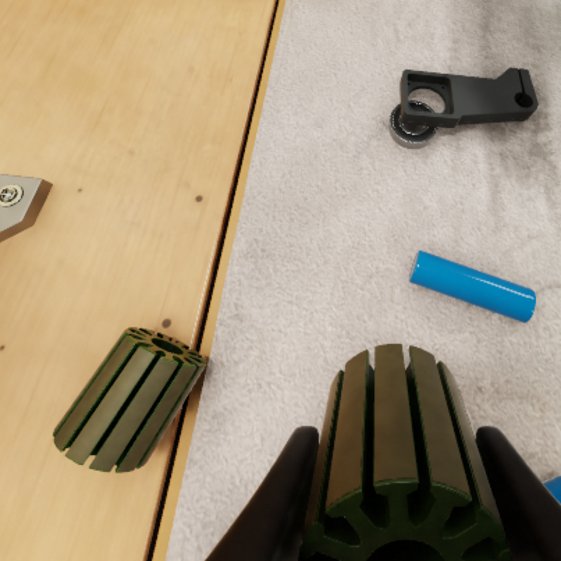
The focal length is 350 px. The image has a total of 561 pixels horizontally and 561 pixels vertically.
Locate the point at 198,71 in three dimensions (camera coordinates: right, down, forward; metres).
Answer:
(-0.056, -0.151, 0.245)

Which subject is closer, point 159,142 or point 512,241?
point 512,241

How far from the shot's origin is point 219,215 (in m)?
0.229

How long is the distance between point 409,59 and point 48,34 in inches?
10.28

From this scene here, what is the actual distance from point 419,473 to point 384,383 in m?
0.019

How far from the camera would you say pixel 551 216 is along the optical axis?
17.9 cm

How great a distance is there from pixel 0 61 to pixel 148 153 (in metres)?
0.132

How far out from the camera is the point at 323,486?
0.276 feet

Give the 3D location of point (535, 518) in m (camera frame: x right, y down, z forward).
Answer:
(0.047, 0.041, 0.067)

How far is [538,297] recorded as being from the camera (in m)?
0.181

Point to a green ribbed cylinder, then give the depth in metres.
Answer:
(389, 538), 0.076 metres

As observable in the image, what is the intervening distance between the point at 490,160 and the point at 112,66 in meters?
0.269

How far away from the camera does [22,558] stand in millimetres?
228

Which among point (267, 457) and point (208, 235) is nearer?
point (267, 457)

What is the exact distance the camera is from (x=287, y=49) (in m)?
0.228

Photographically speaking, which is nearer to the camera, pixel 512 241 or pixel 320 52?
pixel 512 241

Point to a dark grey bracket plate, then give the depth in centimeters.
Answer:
(487,99), 17.8 centimeters

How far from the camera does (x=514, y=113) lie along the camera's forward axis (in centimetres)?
17.5

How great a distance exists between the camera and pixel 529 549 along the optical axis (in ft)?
0.219
